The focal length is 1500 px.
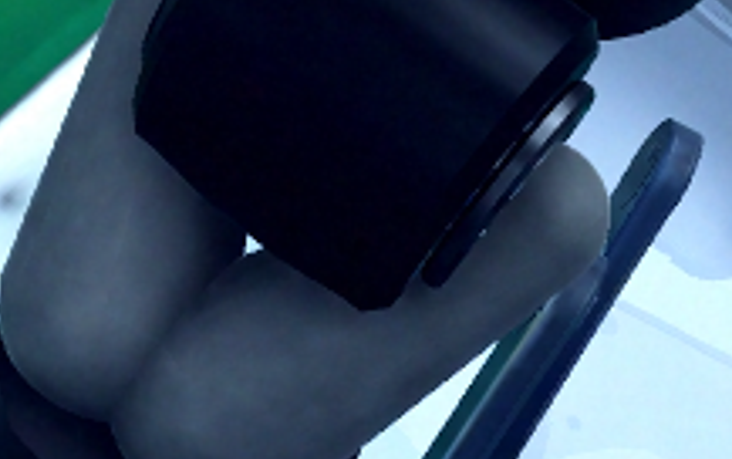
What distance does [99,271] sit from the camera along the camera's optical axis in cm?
22.7

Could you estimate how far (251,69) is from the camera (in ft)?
0.684

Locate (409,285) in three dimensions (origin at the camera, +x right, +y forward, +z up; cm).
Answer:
(0.6, 22.1, -0.8)

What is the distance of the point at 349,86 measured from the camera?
0.676ft

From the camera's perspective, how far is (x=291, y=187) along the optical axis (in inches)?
8.36

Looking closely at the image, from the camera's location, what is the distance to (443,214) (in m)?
0.207

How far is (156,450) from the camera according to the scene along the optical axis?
228 mm

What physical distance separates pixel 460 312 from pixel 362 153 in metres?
0.031

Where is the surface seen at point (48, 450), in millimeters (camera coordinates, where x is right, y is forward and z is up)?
(-50, 233, -35)

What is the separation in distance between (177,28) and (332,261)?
4.0cm

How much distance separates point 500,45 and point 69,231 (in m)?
0.072

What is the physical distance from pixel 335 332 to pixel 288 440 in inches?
0.73

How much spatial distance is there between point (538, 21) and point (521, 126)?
1.6 cm

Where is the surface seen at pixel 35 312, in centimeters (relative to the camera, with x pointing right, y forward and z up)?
(-5.1, 22.9, -1.3)

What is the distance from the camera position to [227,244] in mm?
236

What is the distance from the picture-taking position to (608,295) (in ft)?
1.535

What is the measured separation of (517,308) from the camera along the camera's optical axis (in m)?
0.226
